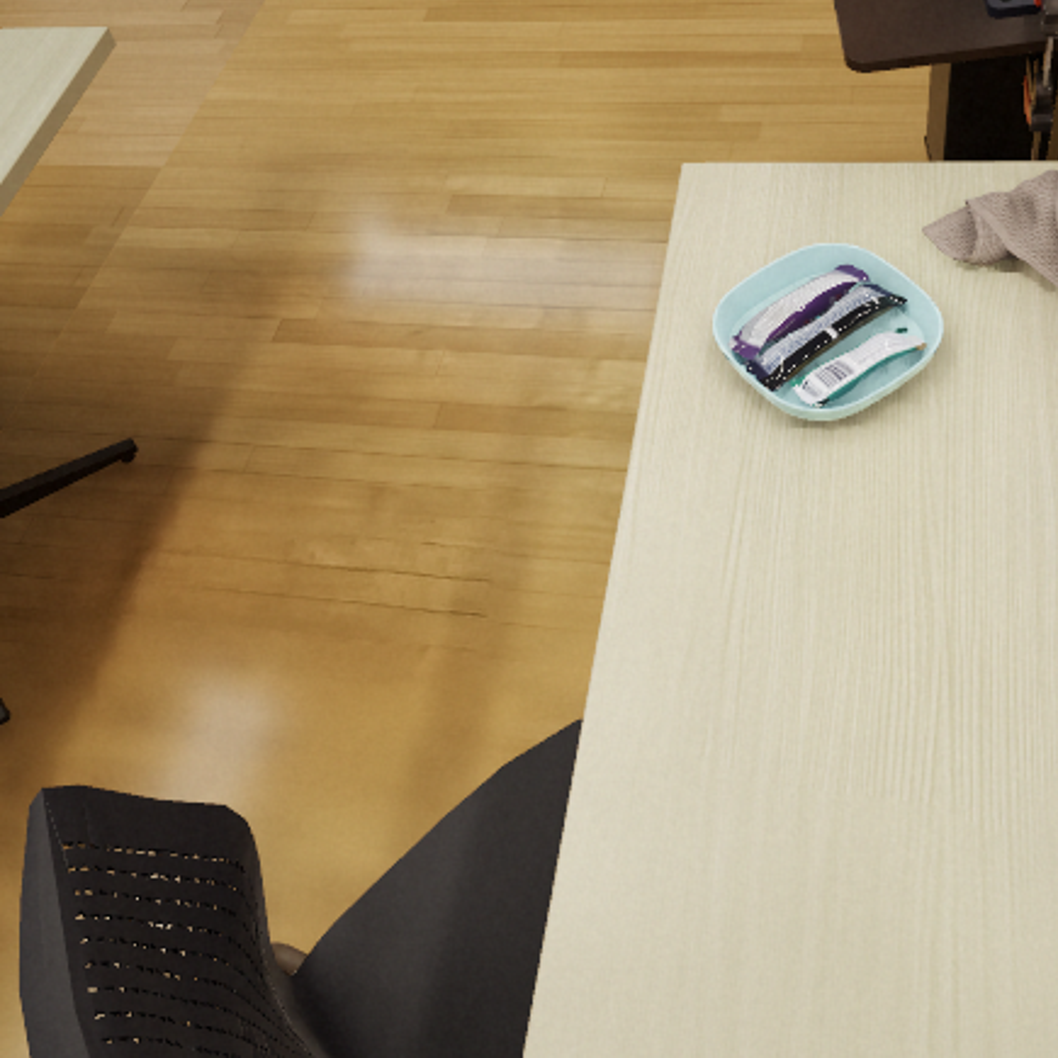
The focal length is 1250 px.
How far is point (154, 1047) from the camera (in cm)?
77.1
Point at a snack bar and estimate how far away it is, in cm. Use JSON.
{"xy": [886, 351], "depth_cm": 109.9}
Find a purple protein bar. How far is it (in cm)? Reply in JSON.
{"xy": [779, 327], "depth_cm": 113.3}
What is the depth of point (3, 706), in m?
1.831
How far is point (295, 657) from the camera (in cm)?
184.2
